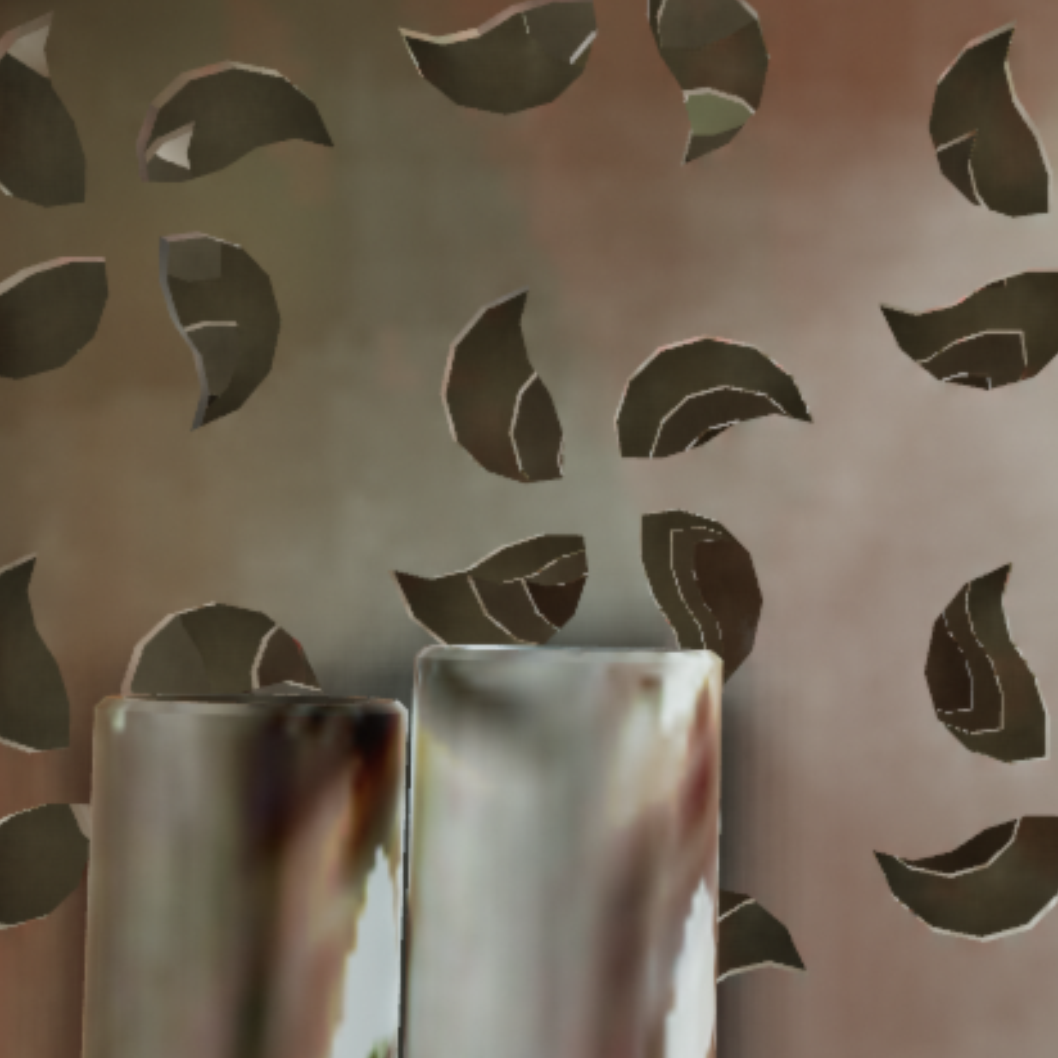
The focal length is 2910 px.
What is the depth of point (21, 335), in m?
0.188
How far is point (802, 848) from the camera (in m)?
0.151
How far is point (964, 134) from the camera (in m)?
0.189
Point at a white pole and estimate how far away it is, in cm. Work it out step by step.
Pixel: (517, 892)
Endpoints: (406, 1010), (716, 1016)
Size in the image = √((716 − 406)² + (1016 − 1010)²) = 310 px
True size ≈ 1.5 cm
Depth = focal length × true size / size in the image = 2910 × 1.5 / 310 = 14.1 cm
